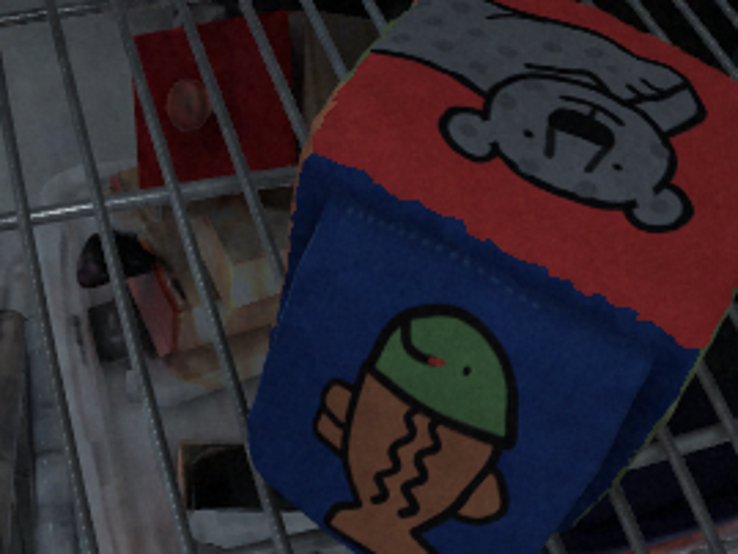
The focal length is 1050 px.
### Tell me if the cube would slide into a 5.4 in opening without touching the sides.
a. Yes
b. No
a

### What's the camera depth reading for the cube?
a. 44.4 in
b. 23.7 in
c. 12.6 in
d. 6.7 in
d

